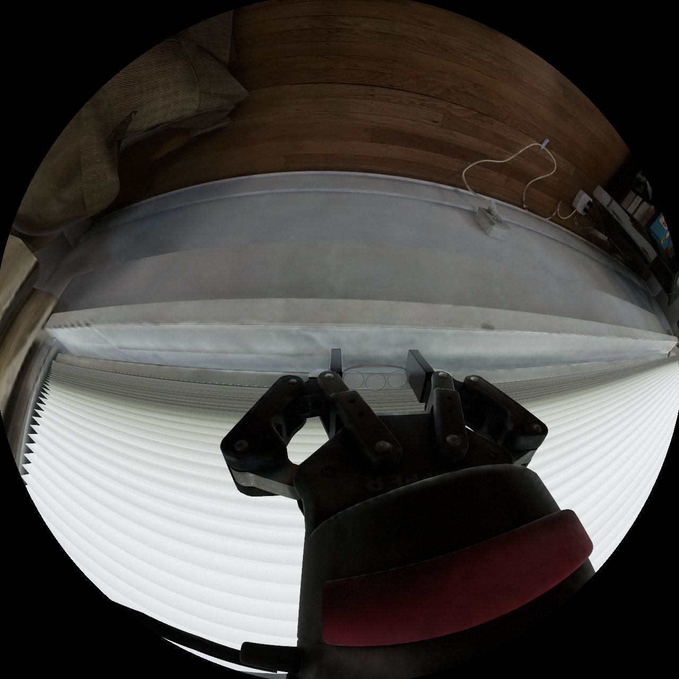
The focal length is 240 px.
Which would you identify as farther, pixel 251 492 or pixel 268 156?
pixel 268 156

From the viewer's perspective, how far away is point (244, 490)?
0.247ft

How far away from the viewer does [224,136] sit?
537 mm

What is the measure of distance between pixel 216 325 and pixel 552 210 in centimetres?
133.5

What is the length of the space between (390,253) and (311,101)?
0.679 meters

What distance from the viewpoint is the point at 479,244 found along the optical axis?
1.656 feet

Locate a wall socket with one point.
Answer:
[494, 224]

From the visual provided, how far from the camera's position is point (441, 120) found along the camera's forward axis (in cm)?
49.8

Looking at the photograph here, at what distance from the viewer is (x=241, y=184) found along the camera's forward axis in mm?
645

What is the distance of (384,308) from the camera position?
167 mm

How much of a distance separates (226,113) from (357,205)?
540 millimetres

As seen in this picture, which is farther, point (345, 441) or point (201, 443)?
point (201, 443)

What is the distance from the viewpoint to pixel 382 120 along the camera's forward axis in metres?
0.528

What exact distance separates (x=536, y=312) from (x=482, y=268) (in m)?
0.095

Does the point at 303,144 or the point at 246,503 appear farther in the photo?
the point at 303,144

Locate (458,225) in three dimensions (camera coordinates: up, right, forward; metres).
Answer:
(0.316, 0.329, 0.551)

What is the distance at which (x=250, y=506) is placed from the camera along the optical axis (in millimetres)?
122

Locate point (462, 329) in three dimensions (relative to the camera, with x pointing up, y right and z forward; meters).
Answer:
(0.007, 0.091, 0.161)
